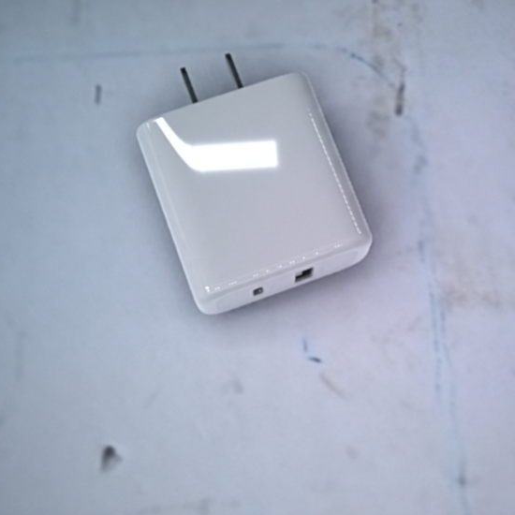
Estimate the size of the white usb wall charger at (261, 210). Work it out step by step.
Real span ≈ 5.2 cm
Edge pixels: (220, 95), (290, 288)
Span in the image = √((290 − 220)² + (288 − 95)²) = 205 px
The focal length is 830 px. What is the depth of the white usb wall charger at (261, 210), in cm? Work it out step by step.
Depth = focal length × real span / span in the image = 830 × 5.2 / 205 = 21.1 cm
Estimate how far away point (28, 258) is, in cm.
22.6
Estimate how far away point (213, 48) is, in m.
0.24
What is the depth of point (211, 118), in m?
0.21
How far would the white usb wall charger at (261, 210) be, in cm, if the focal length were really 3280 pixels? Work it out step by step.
Depth = focal length × real span / span in the image = 3280 × 5.2 / 205 = 83.2 cm
